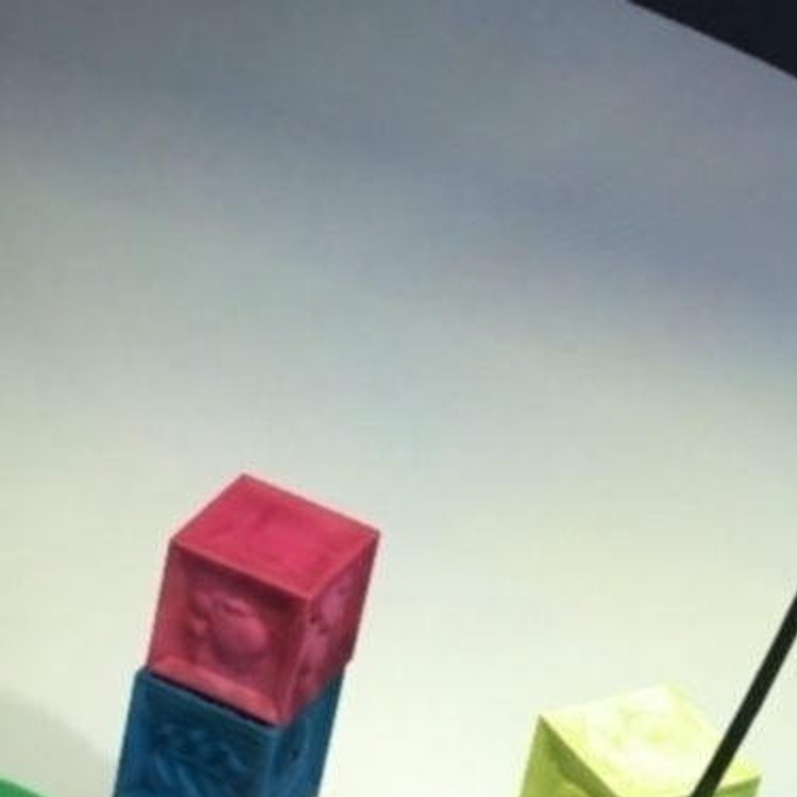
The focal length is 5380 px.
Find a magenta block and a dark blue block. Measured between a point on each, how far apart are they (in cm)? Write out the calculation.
Magenta block: at (260, 594), depth ~ 178.6 cm
Dark blue block: at (266, 768), depth ~ 180.5 cm
Gap across the image ~ 5.9 cm
Depth gap = 180.5 - 178.6 = 1.9 cm
Distance = sqrt(gap across the image**2 + depth gap**2) = sqrt(5.9**2 + 1.9**2) = 6.2 cm
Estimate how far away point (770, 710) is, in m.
2.07
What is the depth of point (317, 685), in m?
1.82
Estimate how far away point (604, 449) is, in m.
2.20
